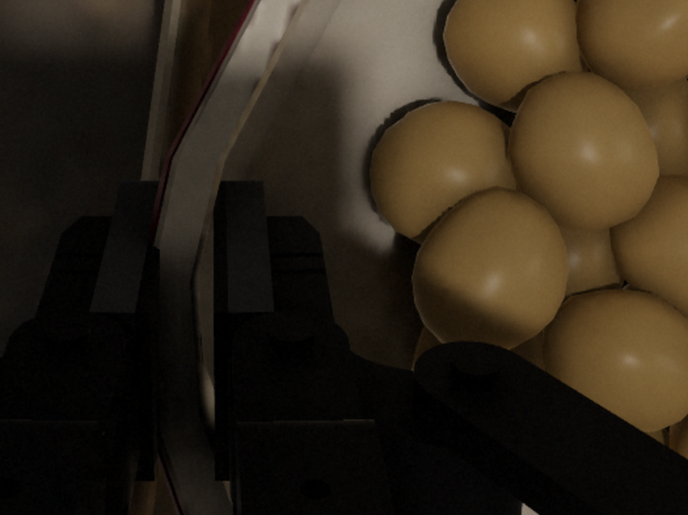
Compared with the fingertips, the dough ball at pixel (604, 150) sits off to the side by 61mm right.
In the wrist view, the vertical jog that puts the tool tip in line with the dough ball at pixel (604, 150) is 6mm up.
The along-axis distance from the fingertips to the dough ball at pixel (604, 150) works out to 26mm.
